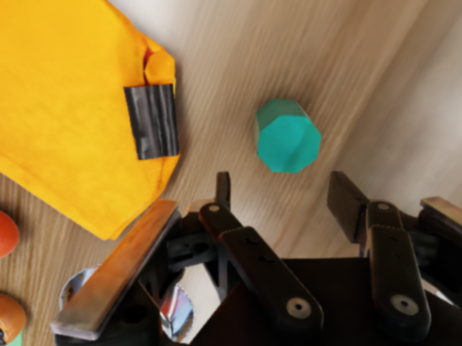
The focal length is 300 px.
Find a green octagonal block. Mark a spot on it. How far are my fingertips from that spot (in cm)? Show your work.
Where the fingertips would meet: at (278, 183), depth ≈ 17.1 cm
Green octagonal block: at (288, 140), depth ≈ 18.1 cm
Forward = object depth − fingertip depth = 18.1 − 17.1 = 1.0 cm
Right of the fingertips ≈ 0.7 cm
Down from the fingertips ≈ -2.5 cm
Distance = √(forward² + right² + down²) = √(1.0² + 0.7² + (-2.5)²) = 2.8 cm
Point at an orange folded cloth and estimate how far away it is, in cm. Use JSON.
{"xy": [47, 32], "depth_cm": 17.3}
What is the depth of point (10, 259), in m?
0.276
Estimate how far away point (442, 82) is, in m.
0.206
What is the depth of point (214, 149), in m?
0.228
